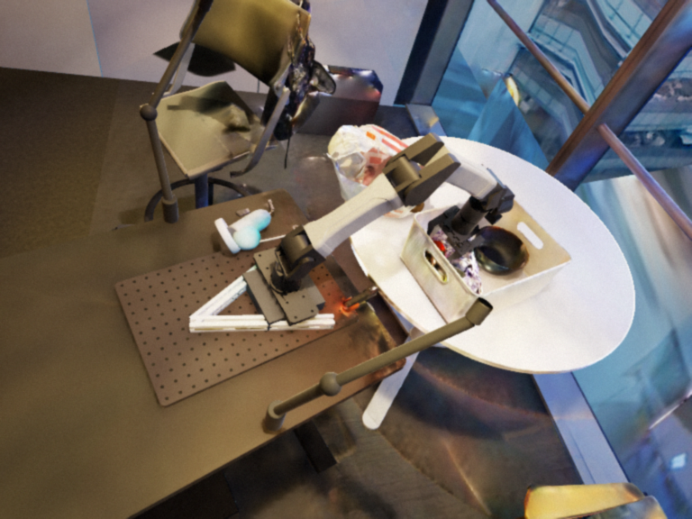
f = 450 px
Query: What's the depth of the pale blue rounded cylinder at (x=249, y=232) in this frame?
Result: 1.07 meters
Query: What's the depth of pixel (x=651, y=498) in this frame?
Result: 1.37 meters
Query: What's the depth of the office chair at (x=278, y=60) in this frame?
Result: 1.39 meters
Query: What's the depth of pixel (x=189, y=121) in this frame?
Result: 1.66 meters
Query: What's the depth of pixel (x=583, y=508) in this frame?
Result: 1.15 meters
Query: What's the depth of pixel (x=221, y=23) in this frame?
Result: 1.45 meters
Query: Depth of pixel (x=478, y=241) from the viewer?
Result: 1.17 meters
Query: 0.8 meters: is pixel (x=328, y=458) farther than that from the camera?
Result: Yep
